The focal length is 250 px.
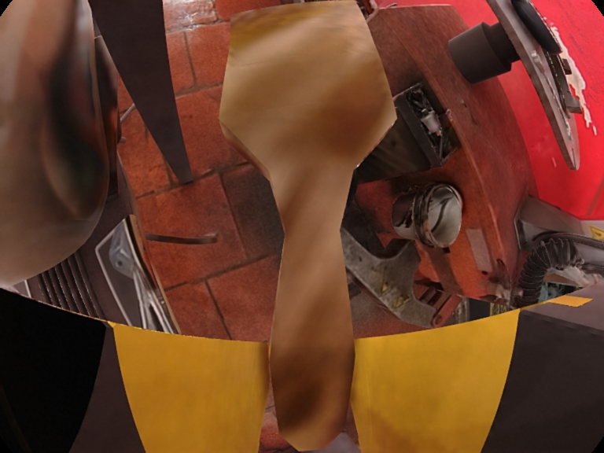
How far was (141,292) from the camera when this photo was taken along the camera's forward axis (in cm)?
38.5

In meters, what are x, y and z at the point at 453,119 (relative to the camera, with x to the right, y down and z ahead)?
(0.282, -0.198, 0.384)

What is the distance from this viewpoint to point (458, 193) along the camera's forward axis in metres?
0.478

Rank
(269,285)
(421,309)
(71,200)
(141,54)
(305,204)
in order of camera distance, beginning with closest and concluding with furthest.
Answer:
(305,204)
(141,54)
(71,200)
(421,309)
(269,285)

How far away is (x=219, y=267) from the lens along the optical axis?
765 millimetres

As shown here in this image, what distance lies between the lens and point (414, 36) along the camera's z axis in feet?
1.135

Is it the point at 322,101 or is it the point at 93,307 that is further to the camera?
the point at 93,307

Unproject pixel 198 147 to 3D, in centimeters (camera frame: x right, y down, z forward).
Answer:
(-32.7, -25.0, 73.1)

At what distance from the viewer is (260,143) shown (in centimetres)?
6.2

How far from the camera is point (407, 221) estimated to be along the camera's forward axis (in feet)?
1.590

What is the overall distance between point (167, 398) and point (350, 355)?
51mm

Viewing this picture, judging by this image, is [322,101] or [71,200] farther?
[71,200]

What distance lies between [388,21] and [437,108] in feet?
0.618

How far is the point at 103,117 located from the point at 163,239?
0.369 meters

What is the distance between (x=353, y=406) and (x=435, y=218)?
22.16 inches

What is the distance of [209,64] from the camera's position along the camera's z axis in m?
0.726

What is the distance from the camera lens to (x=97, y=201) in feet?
0.888
